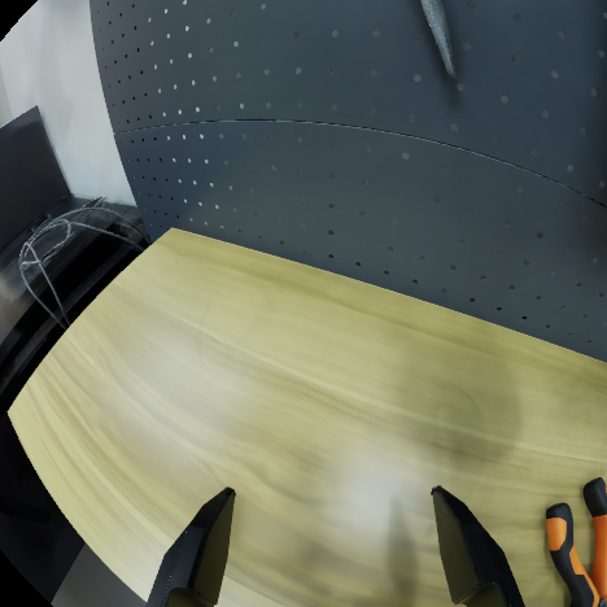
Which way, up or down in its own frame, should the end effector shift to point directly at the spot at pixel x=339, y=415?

down

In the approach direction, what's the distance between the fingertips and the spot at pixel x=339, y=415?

7.1 centimeters

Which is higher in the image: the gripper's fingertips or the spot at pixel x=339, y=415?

the spot at pixel x=339, y=415

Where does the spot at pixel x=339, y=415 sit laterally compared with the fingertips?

0.3 centimeters to the right

